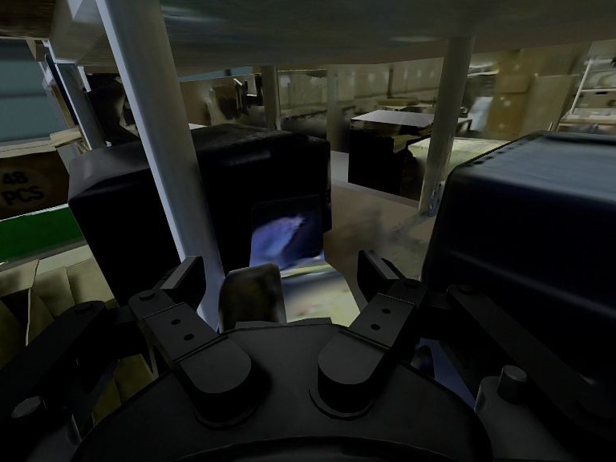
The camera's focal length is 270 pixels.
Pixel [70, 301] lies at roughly 54.9 centimetres from the camera.
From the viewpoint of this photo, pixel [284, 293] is 17.4 centimetres away.
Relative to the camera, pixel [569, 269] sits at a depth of 18.7 centimetres.
